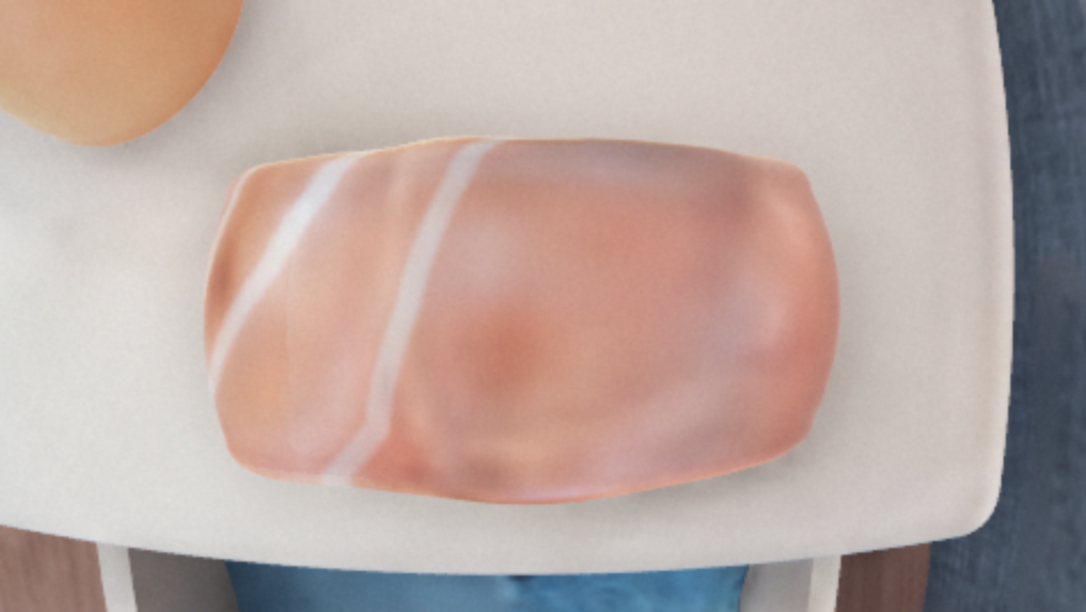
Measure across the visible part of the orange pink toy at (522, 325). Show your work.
Physical size ≈ 2.7 cm
Opposite edges: (522, 138), (522, 504)
Apparent size = 504 - 138 = 366 px
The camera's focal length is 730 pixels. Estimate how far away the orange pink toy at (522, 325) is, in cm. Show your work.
Distance from the camera = focal length * physical size / apparent size = 730 * 2.7 / 366 = 5.4 cm
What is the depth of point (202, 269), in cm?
7.9
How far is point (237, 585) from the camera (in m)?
0.130
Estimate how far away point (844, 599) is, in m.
0.178
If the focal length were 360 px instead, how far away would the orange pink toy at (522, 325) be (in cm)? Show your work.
Distance from the camera = focal length * physical size / apparent size = 360 * 2.7 / 366 = 2.7 cm
